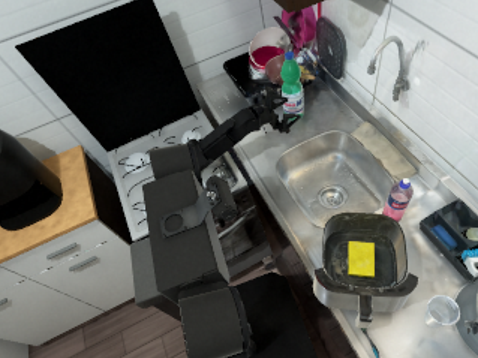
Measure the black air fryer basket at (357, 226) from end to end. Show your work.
Real size ~ 33.5 cm
Endpoints: (365, 213), (365, 327)
Size in pixels = 327 - 213 = 114 px
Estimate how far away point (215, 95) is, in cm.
153.3
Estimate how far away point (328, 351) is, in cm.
172.6
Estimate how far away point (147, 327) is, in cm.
191.6
